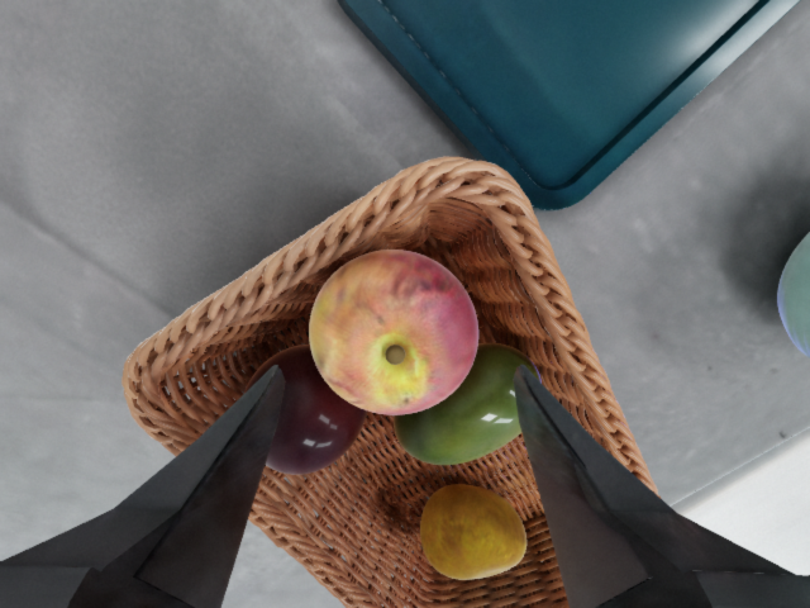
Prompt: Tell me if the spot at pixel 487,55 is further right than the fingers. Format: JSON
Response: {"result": true}

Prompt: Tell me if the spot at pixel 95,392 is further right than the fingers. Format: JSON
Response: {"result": false}

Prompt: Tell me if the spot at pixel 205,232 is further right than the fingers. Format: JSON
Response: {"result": false}

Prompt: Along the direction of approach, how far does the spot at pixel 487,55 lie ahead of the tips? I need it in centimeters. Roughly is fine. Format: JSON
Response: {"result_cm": 10}

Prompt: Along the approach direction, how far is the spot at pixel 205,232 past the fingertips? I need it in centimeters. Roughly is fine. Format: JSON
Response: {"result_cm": 8}

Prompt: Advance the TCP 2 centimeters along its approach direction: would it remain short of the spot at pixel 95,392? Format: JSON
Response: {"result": true}

